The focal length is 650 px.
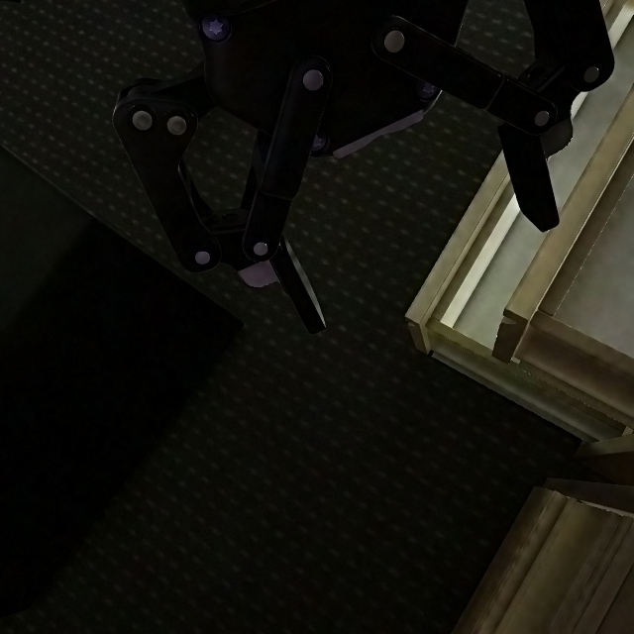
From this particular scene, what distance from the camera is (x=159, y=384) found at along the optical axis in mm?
884

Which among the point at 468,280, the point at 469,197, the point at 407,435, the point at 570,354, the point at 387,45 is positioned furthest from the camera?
the point at 469,197

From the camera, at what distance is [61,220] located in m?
0.581

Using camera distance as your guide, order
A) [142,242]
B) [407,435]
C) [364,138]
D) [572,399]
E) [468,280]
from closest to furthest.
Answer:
1. [364,138]
2. [572,399]
3. [468,280]
4. [407,435]
5. [142,242]

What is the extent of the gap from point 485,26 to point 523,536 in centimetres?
79.7

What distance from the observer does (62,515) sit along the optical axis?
87.7 centimetres

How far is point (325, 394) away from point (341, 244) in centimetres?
23.8

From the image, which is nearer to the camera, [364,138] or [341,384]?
[364,138]

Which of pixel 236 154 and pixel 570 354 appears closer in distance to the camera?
pixel 570 354

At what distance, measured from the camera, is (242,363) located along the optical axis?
1.007 metres

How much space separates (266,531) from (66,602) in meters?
0.329

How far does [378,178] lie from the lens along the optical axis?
40.58 inches

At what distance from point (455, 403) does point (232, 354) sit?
348 millimetres

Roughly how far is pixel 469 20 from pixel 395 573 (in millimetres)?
870

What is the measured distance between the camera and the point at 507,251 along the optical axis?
899 mm

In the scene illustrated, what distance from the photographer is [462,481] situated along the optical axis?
0.902m

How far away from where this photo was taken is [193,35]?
1167 mm

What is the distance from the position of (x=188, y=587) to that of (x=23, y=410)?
1.401 feet

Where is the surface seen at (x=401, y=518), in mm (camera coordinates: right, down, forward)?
(119, 283, 907)

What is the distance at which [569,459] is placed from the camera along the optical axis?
2.890 ft

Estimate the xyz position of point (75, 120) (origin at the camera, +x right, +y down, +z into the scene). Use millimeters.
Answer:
(-439, -358, 1176)

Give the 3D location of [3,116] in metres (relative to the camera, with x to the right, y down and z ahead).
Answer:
(-0.588, -0.376, 1.212)

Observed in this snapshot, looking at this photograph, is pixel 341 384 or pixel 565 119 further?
pixel 341 384
